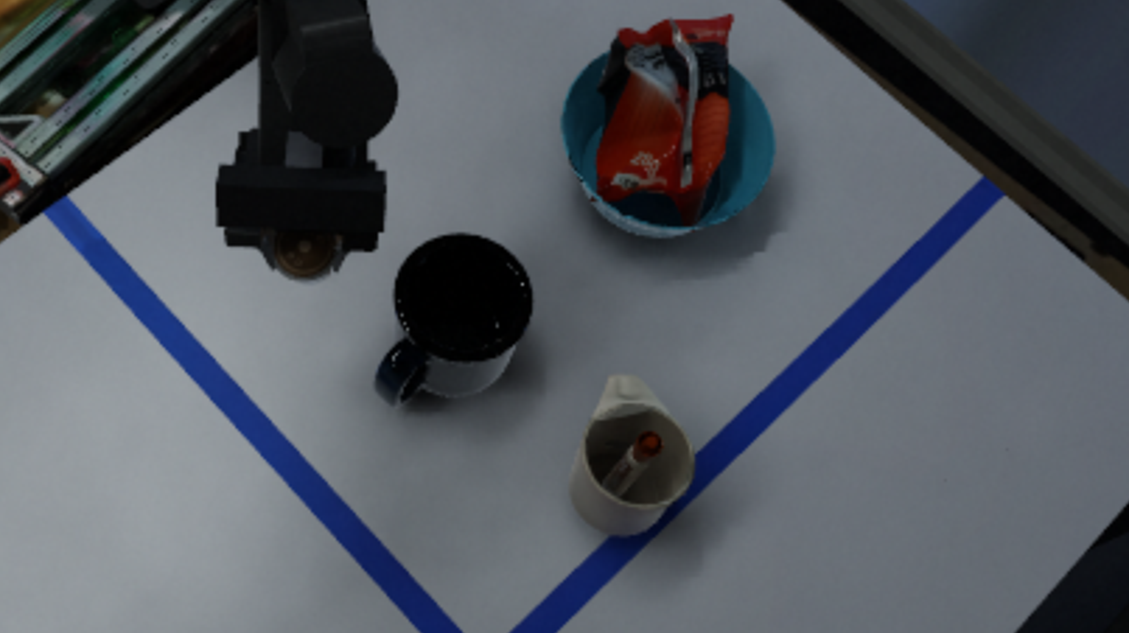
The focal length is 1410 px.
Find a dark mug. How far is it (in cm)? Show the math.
Position in the image: (480, 284)
Opposite edges: (442, 394), (477, 235)
Size in pixels = √((477 - 442)² + (394 - 235)²) = 163 px
Actual size ≈ 12.7 cm
Depth = focal length × actual size / size in pixels = 1410 × 12.7 / 163 = 109.9 cm
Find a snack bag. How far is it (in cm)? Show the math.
Position in the image: (640, 133)
Opposite edges: (658, 192), (667, 19)
Size in pixels = √((667 - 658)² + (192 - 19)²) = 173 px
Actual size ≈ 13.8 cm
Depth = focal length × actual size / size in pixels = 1410 × 13.8 / 173 = 112.5 cm
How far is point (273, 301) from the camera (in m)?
1.133
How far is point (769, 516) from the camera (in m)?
1.095
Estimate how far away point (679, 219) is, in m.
1.190
